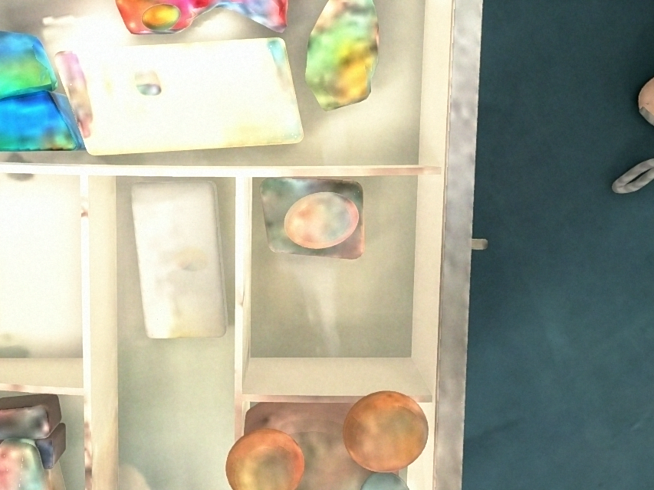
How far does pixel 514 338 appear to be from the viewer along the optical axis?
45.5cm

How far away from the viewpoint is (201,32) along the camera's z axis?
232 mm

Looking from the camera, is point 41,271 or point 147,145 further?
point 41,271

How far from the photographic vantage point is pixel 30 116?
8.38 inches

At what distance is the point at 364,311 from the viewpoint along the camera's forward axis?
0.243 metres

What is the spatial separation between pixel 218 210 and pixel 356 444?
7.8 cm

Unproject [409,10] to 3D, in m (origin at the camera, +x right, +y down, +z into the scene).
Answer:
(0.023, -0.065, 0.234)

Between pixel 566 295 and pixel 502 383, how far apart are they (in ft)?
0.192

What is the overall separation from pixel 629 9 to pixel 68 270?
1.090ft

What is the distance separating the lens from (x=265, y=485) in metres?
0.193

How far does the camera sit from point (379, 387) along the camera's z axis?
21.3 centimetres

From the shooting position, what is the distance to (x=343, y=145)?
0.237m

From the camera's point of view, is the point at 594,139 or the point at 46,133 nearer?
the point at 46,133

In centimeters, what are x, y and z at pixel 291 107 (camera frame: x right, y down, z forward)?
(-0.9, -3.6, 21.8)

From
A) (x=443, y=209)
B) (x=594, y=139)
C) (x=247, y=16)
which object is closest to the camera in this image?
(x=443, y=209)

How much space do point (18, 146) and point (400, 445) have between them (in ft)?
0.394

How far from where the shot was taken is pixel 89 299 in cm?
20.7

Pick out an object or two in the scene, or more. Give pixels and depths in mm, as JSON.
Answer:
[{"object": "white eraser", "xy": [170, 210], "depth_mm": 225}, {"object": "cream rectangular block", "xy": [231, 109], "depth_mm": 217}]
